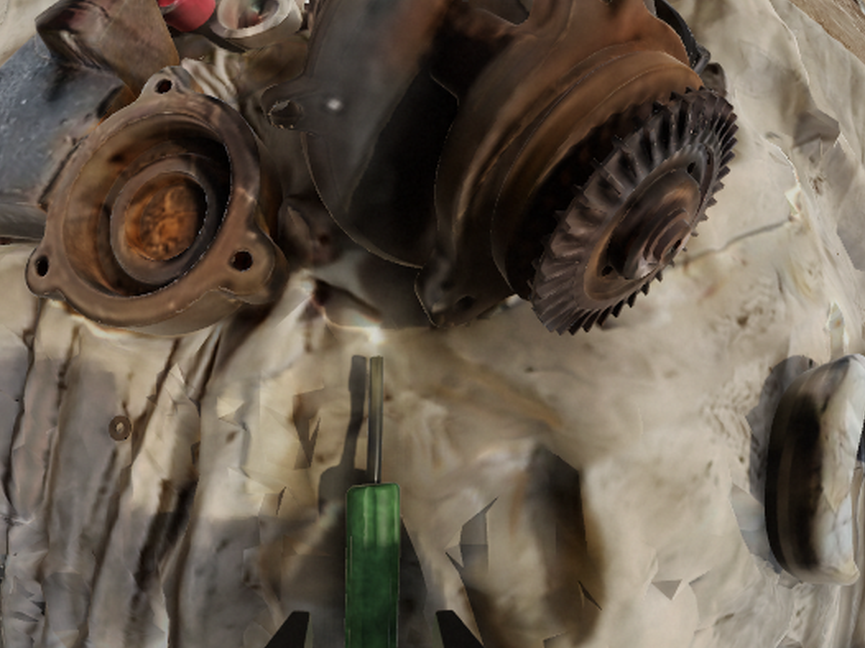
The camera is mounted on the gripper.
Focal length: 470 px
Q: to reach the green-handled screwdriver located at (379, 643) the gripper should move how much each direction in its frame
Answer in inches. Answer in a sentence.
A: In the tool frame, the green-handled screwdriver is offset from the fingertips by 0.1 inches right, 0.6 inches down and 0.2 inches forward.
Q: The red plastic cap located at (188, 0) is on the left or the right of the end effector? Answer in a sentence.
A: The red plastic cap located at (188, 0) is positioned to the gripper's left.
Q: Side offset from my fingertips to the whitish hollow cylinder located at (247, 18)? Answer in inches. Answer in a sentence.
A: Seen from the wrist camera, the whitish hollow cylinder located at (247, 18) is offset from the fingertips by 2.4 inches left.
Q: How far left/right, up/down and in/out from the fingertips is the point at (742, 145)? Answer in inches. Answer in a sentence.
A: The arm brings its fingertips to the point at (742, 145) by translating the gripper 6.3 inches right, 5.1 inches up and 3.2 inches forward.
